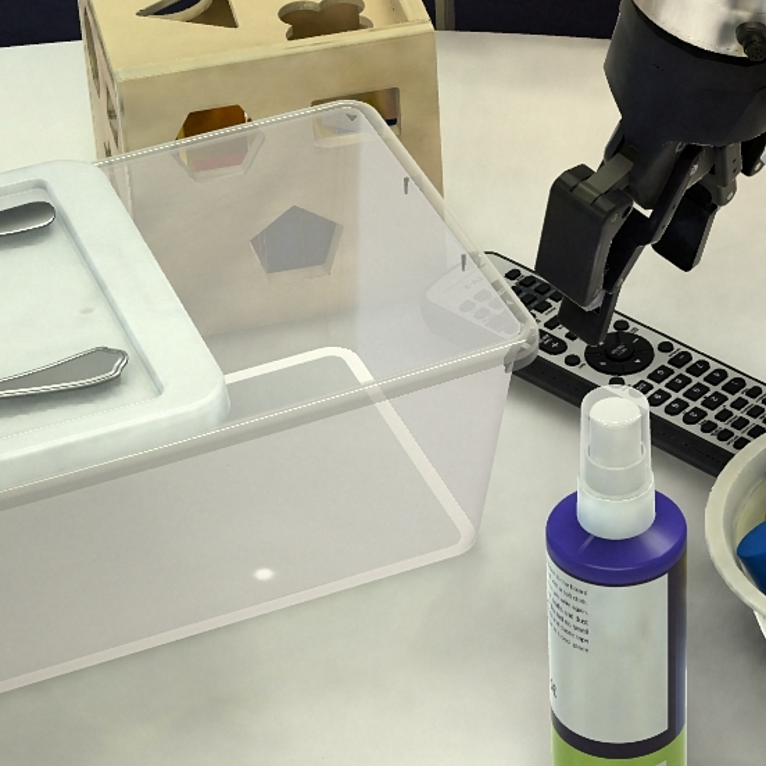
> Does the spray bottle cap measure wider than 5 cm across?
No
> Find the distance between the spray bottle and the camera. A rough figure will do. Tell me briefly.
Depth: 125 cm.
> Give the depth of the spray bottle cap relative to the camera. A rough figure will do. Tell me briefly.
123 cm, roughly.
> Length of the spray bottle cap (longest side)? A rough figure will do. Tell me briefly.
4 cm or so.
